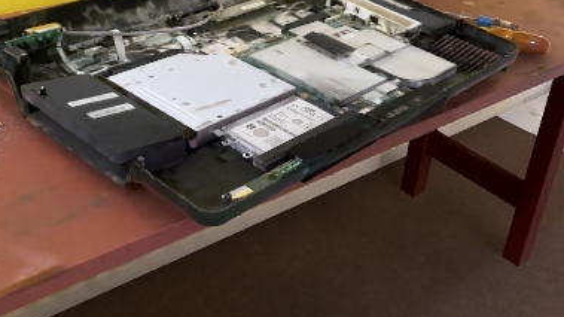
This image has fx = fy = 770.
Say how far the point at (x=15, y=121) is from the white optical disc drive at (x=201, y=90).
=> ~17.0 centimeters.
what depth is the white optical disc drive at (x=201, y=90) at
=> ~73.8 centimeters.
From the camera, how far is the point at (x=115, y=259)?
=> ~58.2 centimeters.
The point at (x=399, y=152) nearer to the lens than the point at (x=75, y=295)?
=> No.
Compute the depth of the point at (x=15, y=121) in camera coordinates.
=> ~71.5 centimeters.
